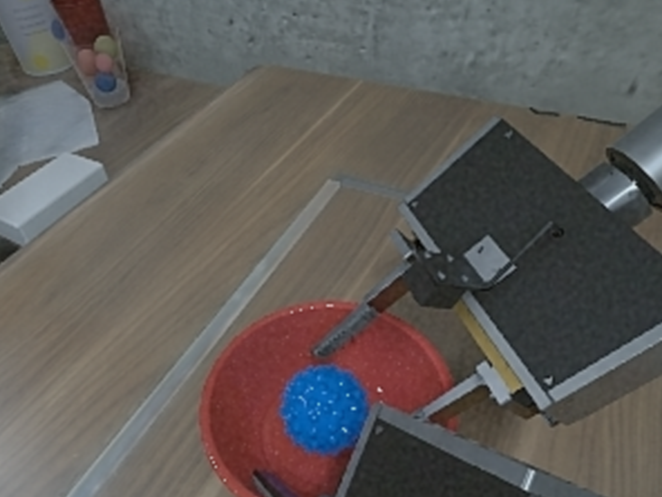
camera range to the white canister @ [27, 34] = 900 millimetres
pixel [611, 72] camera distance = 622 millimetres
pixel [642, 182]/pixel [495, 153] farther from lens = pixel [495, 153]
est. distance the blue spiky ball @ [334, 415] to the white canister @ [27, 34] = 953 millimetres
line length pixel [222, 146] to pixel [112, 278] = 245 millimetres
